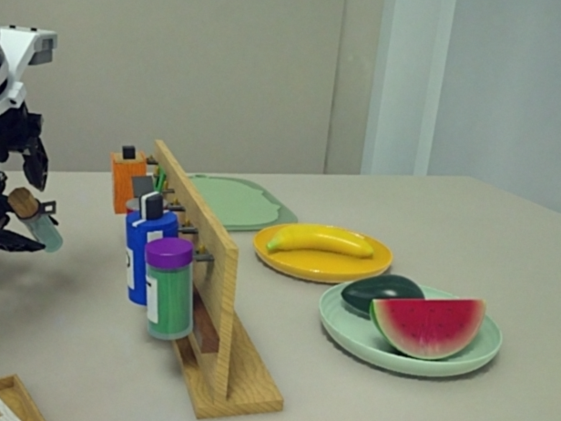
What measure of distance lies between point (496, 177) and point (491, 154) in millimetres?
76

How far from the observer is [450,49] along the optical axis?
7.124 feet

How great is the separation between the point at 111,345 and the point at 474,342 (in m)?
0.39

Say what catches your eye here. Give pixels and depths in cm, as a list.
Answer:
- yellow banana [327,236]: 91.7 cm
- red watermelon slice [408,322]: 63.9 cm
- blue cylinder [144,217]: 55.6 cm
- purple-lidded green jar [176,292]: 50.2 cm
- flask [39,220]: 61.9 cm

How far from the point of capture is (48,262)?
0.80 metres

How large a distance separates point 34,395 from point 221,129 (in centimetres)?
113.8

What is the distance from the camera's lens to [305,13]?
1.59 meters

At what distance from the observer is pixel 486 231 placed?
1.14m

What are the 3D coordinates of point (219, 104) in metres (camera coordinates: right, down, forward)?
(-0.154, -0.269, 1.581)

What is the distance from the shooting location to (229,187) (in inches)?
48.01

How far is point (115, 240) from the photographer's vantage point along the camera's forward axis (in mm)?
900

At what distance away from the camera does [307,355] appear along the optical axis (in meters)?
0.64

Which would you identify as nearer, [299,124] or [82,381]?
[82,381]

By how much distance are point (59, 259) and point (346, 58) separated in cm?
112.6

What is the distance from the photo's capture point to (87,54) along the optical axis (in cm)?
143.6

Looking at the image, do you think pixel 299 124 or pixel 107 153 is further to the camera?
pixel 299 124

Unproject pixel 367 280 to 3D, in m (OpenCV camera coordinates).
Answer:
(0.099, 0.079, 0.721)
